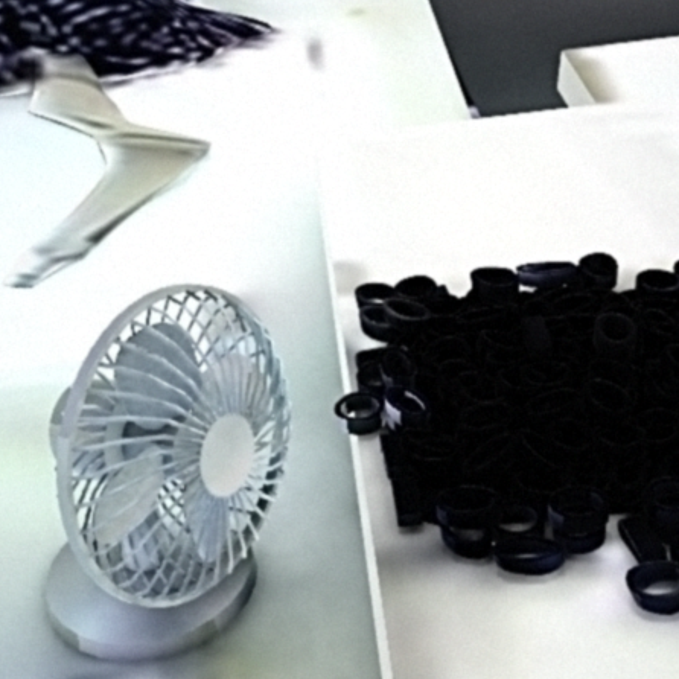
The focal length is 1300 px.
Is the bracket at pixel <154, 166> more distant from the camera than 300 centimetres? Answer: Nope.
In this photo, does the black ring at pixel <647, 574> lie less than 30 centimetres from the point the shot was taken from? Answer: Nope.
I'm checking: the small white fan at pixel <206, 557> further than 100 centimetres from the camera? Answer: Nope.
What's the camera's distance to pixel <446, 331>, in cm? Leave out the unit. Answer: 93.5
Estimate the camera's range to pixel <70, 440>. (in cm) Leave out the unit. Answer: 67.2
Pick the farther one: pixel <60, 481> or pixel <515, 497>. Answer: pixel <515, 497>
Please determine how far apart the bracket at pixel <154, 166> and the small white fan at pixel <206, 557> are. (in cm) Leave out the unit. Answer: 68.6
